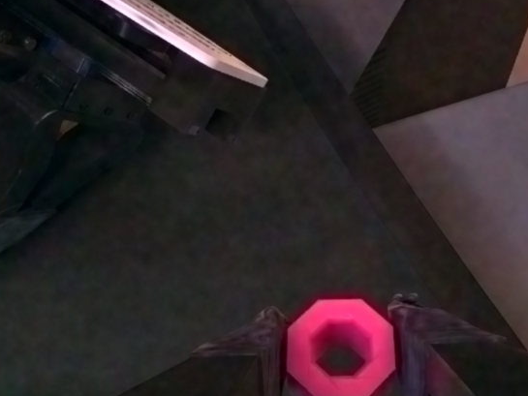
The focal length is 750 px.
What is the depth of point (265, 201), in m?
0.309
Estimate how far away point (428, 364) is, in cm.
12.3
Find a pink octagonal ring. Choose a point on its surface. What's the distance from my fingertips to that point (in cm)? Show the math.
Where the fingertips would meet: pixel (338, 320), depth ~ 14.9 cm
Pink octagonal ring: pixel (333, 322), depth ~ 14.2 cm
Forward = object depth - fingertip depth = 14.2 - 14.9 = -0.7 cm
Right of the fingertips ~ -0.1 cm
Down from the fingertips ~ -0.1 cm
Distance = sqrt(forward**2 + right**2 + down**2) = sqrt((-0.7)**2 + (-0.1)**2 + (-0.1)**2) = 0.7 cm
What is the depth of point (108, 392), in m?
0.271
